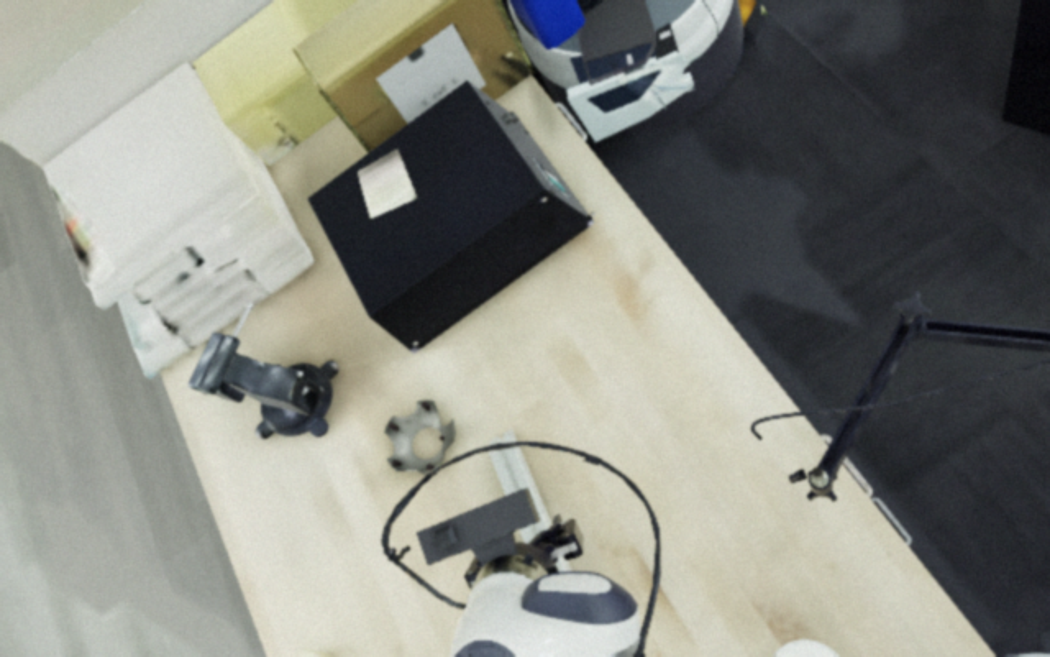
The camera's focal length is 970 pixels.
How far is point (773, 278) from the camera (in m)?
2.295
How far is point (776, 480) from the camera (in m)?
1.244
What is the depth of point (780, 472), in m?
1.246
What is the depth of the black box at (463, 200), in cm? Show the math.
Actual size ≈ 35.9 cm
Opposite edges: (351, 283), (538, 146)
Size in the image = √((538 − 351)² + (283 − 146)²) = 232 px
Distance from the camera = focal length × actual size / size in the image = 970 × 35.9 / 232 = 150.1 cm
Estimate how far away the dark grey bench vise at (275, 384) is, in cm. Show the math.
Actual size ≈ 21.9 cm
Opposite edges: (210, 337), (328, 422)
Size in the image = √((328 − 210)² + (422 − 337)²) = 145 px
Distance from the camera = focal length × actual size / size in the image = 970 × 21.9 / 145 = 146.5 cm
